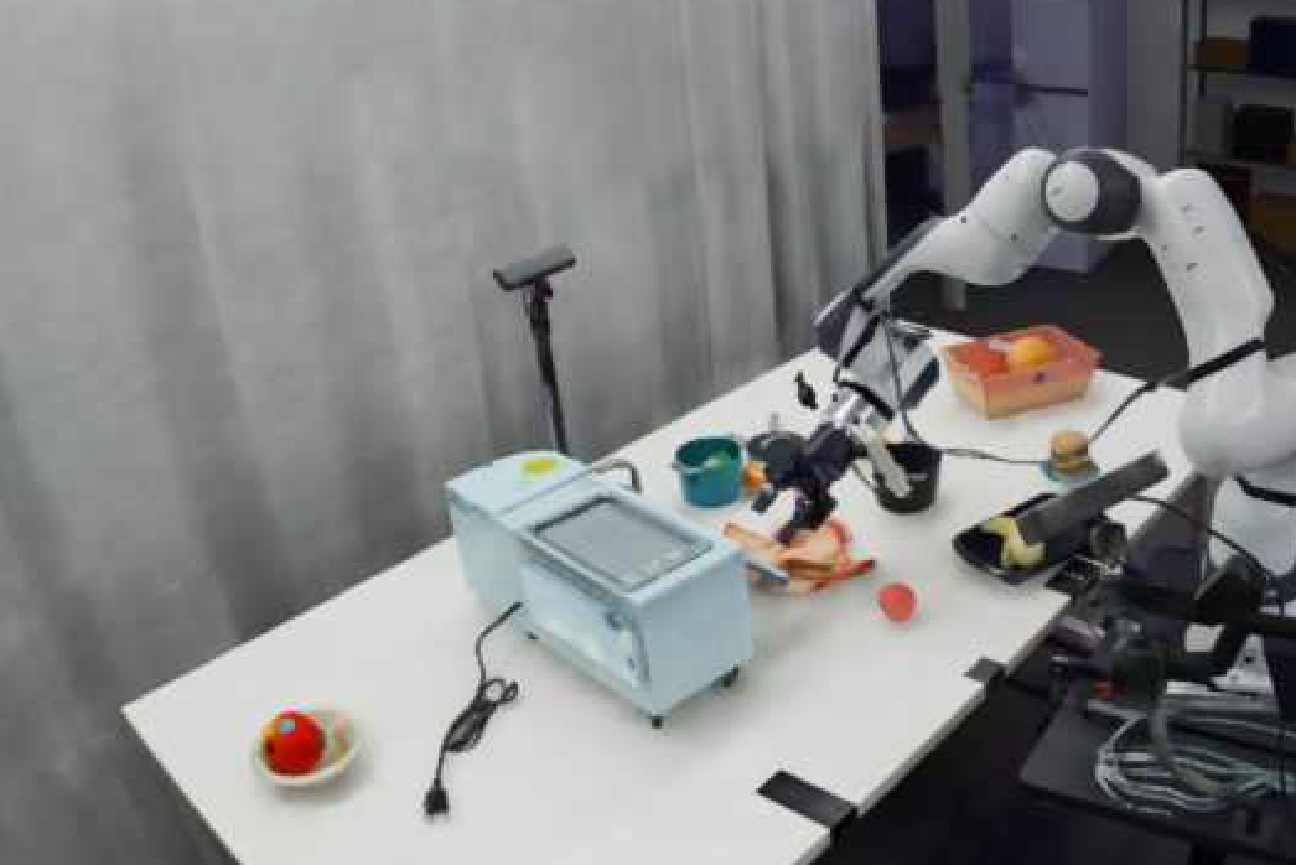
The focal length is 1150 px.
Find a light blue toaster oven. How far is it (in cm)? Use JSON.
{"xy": [727, 596], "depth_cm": 142.8}
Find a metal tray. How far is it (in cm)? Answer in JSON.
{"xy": [625, 544], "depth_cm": 146.1}
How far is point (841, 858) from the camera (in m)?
2.17
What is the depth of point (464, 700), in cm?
148.0
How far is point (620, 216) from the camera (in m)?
2.13
